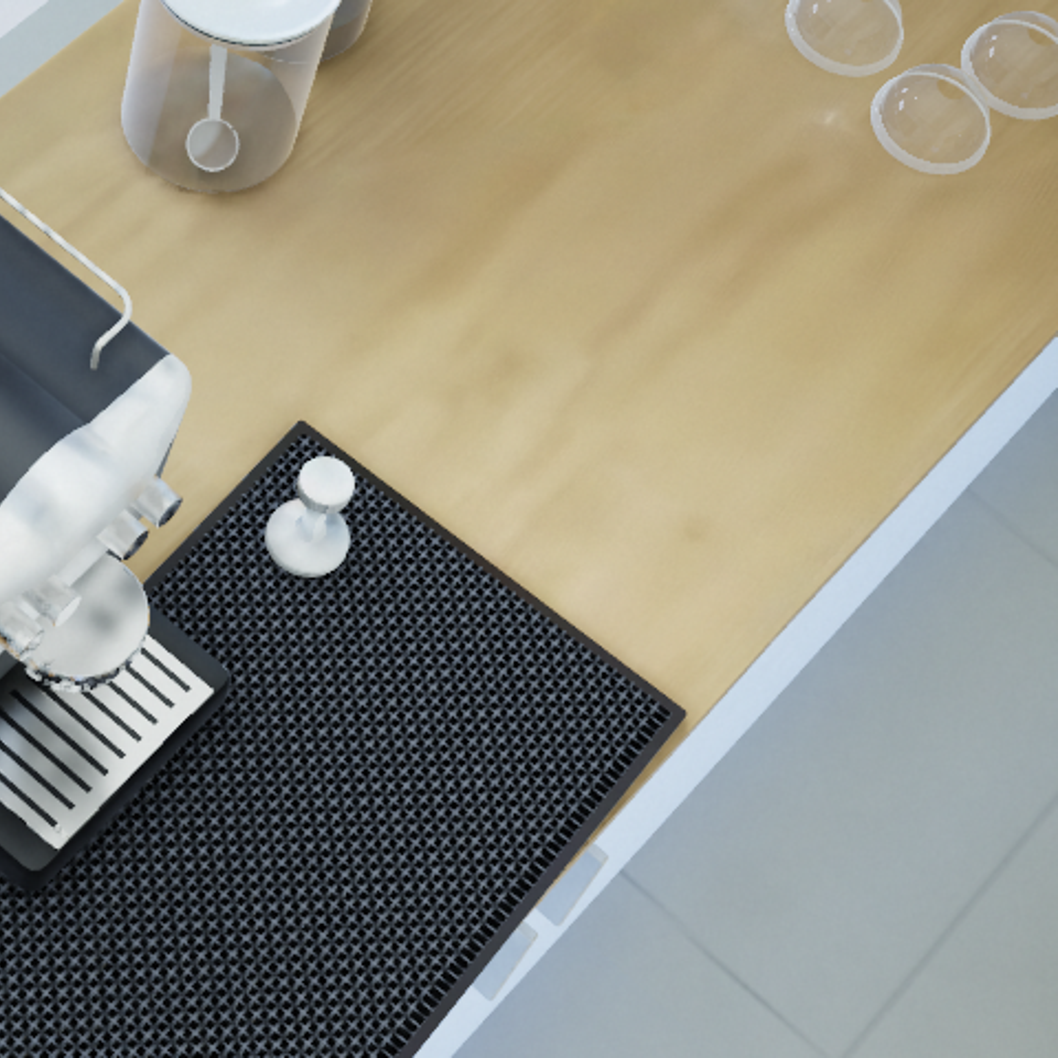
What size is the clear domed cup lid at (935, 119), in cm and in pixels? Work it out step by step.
Real span ~ 7.8 cm
Endpoints: (871, 119), (989, 119)
Span in the image = 989 - 871 = 118 px
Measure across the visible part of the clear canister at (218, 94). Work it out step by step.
Real span ~ 11.3 cm
Endpoints: (128, 78), (303, 110)
Span in the image = sqrt((303 - 128)**2 + (110 - 78)**2) = 178 px
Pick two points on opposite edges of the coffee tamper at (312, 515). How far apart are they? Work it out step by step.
Real span ~ 4.4 cm
Endpoints: (289, 500), (350, 540)
Span in the image = sqrt((350 - 289)**2 + (540 - 500)**2) = 73 px
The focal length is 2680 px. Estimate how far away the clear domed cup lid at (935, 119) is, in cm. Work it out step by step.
Distance = focal length * real span / span in the image = 2680 * 7.8 / 118 = 177.2 cm
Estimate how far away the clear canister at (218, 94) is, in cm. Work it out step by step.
Distance = focal length * real span / span in the image = 2680 * 11.3 / 178 = 170.1 cm
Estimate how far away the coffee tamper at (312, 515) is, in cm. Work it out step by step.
Distance = focal length * real span / span in the image = 2680 * 4.4 / 73 = 161.5 cm
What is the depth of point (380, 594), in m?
1.610
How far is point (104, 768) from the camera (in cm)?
148.6
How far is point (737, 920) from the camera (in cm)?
243.5
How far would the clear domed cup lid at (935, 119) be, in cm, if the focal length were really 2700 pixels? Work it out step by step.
Distance = focal length * real span / span in the image = 2700 * 7.8 / 118 = 178.5 cm
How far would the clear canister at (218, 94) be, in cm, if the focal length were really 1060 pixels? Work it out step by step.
Distance = focal length * real span / span in the image = 1060 * 11.3 / 178 = 67.3 cm
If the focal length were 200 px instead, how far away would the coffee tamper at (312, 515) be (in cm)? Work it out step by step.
Distance = focal length * real span / span in the image = 200 * 4.4 / 73 = 12.1 cm
